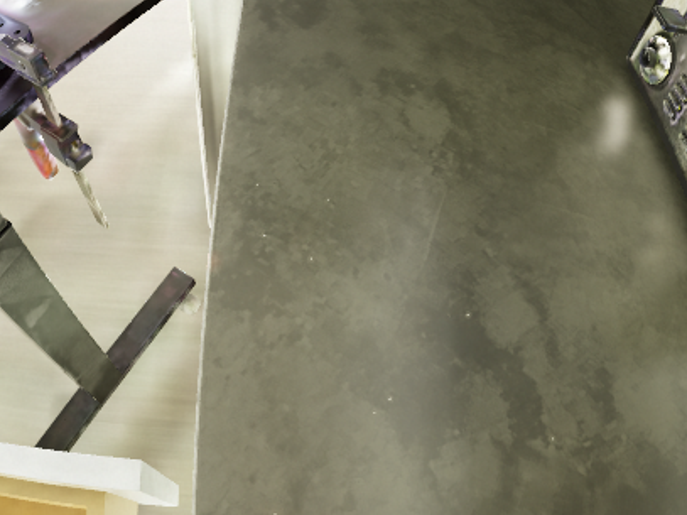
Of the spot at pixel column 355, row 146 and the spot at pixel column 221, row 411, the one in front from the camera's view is the spot at pixel column 221, row 411.
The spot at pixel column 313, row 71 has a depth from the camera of 40.8 cm.
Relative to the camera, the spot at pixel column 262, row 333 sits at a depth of 29.7 cm.
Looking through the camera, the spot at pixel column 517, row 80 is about 44.2 cm away.
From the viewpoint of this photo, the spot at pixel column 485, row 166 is 38.4 cm away.
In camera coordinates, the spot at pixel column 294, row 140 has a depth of 36.9 cm.
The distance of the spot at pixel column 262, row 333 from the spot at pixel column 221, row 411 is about 5.0 cm.
